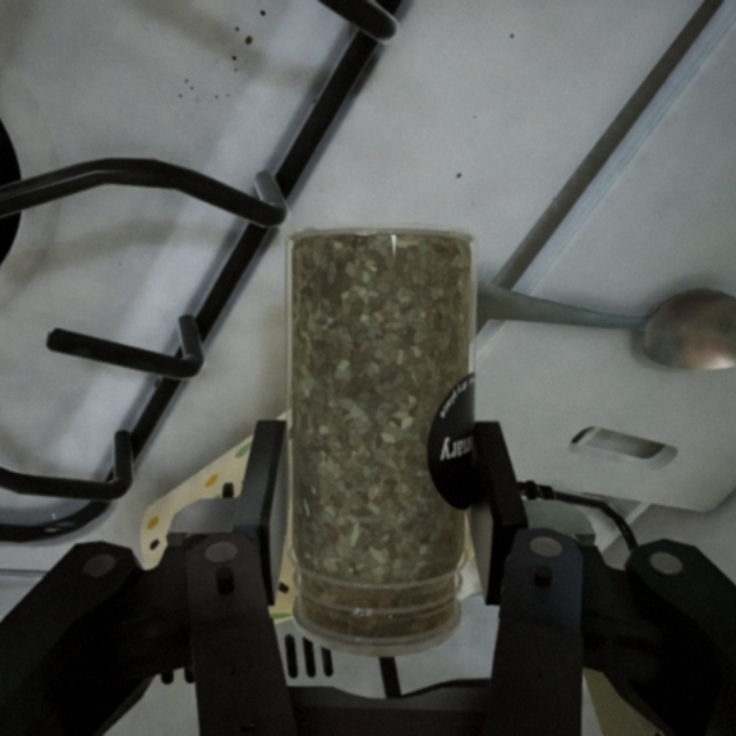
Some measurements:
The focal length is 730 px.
Lining my fingers up with the silver spoon at (682, 320) takes a sideways move of 146 mm right.
The gap between the jaw tips and the black stove grate at (376, 14) is about 107 mm.
